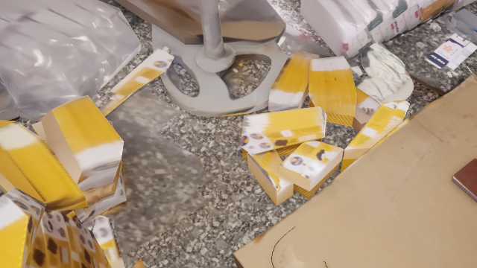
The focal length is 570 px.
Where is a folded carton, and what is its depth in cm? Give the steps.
Position in the image: (164, 62)
Edge pixels: (117, 99), (169, 53)
Span in the image = √((169 − 117)² + (99 − 53)²) = 69 px
True span ≈ 22.0 cm
Distance = focal length × true span ÷ span in the image = 570 × 22.0 ÷ 69 = 181.7 cm
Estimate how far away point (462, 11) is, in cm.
188.4
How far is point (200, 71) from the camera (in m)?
1.778
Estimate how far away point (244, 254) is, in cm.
128.4
